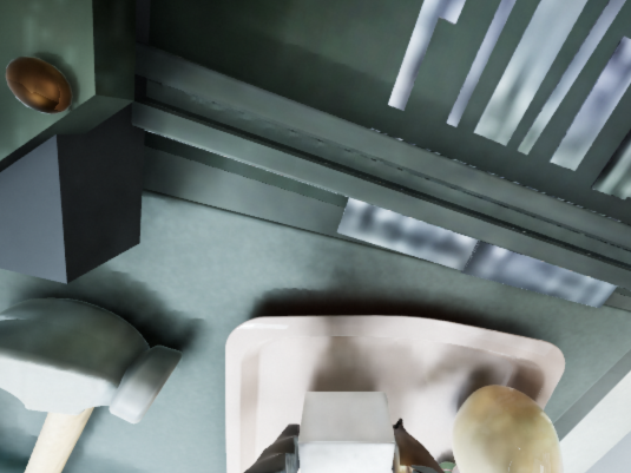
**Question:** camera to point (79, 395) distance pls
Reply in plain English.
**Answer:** Point (79, 395) sits about 10.3 centimetres away.

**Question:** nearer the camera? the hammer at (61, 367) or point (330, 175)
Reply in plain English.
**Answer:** Point (330, 175) is closest.

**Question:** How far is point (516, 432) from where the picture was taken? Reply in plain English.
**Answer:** Its depth is about 8.9 centimetres.

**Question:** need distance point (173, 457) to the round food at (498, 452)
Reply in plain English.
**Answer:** It comes to 17.3 centimetres.

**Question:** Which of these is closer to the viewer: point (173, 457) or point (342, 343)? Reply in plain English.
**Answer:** Should be point (342, 343).

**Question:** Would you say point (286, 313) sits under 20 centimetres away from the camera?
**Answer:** Yes.

